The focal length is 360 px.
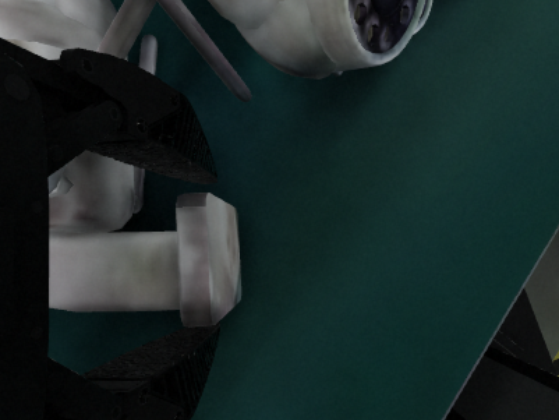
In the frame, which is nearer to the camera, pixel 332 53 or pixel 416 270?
pixel 332 53

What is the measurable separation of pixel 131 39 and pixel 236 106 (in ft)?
0.33

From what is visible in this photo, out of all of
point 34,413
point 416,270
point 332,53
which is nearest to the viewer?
point 34,413

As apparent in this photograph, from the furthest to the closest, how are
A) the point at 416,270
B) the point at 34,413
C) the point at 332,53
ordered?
the point at 416,270
the point at 332,53
the point at 34,413

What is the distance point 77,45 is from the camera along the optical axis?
197mm

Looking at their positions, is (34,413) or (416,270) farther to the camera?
(416,270)

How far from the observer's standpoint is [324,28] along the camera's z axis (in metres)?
0.13

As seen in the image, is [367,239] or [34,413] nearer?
[34,413]

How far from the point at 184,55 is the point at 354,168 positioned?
142 millimetres

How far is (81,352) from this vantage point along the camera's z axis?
0.25 meters

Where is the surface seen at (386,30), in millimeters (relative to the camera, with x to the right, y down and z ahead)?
(47, -73, 143)

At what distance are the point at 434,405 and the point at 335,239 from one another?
0.486 ft

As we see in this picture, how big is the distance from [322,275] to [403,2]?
0.18 metres

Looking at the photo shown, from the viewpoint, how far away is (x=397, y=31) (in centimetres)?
14.3

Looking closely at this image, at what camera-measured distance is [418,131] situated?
0.27 metres

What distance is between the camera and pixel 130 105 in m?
0.13

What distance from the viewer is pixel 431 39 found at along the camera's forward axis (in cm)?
27.9

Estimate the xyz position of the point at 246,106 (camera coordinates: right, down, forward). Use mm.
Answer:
(-17, -73, 269)

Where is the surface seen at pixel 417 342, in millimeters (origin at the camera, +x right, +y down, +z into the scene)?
(110, 101, 255)

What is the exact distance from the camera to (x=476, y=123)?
0.27 meters

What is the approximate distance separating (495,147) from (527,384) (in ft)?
1.26

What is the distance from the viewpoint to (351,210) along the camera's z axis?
264mm

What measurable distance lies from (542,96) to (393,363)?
25.8 cm
